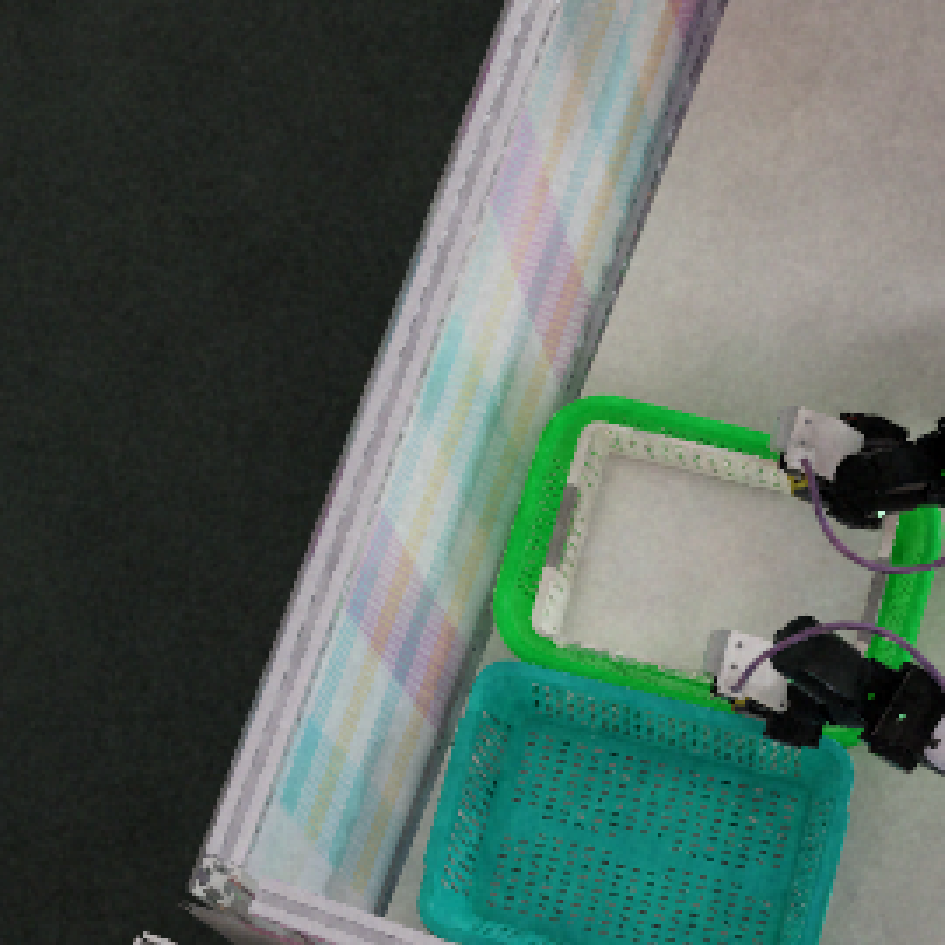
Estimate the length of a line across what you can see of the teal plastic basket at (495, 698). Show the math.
Actual size ≈ 35.8 cm
Edge pixels: (441, 791), (832, 884)
Size in the image = √((832 - 441)² + (884 - 791)²) = 402 px
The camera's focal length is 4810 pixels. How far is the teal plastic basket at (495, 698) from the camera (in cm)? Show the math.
Depth = focal length × actual size / size in the image = 4810 × 35.8 / 402 = 428.4 cm
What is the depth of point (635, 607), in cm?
445.2
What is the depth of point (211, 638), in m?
5.355
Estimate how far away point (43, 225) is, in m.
5.504
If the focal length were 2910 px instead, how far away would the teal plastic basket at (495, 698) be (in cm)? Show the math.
Depth = focal length × actual size / size in the image = 2910 × 35.8 / 402 = 259.1 cm
